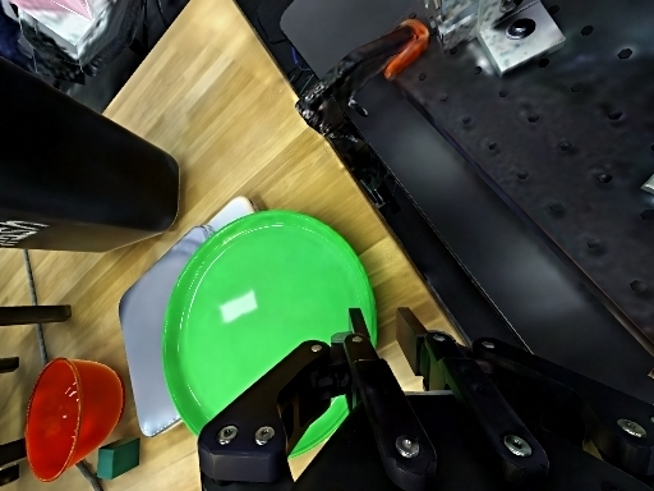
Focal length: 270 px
The z-distance from the camera to the red bowl at pixel <60, 397> is 0.31 meters.
The z-distance from the camera to the green block at pixel <123, 458> is 0.26 meters.
The z-distance from the camera to the dark wooden furniture at pixel <32, 311> is 0.36 meters.
The z-distance from the camera to point <262, 265> is 0.22 meters.
The z-distance from the camera to point <27, 345> is 0.44 meters.
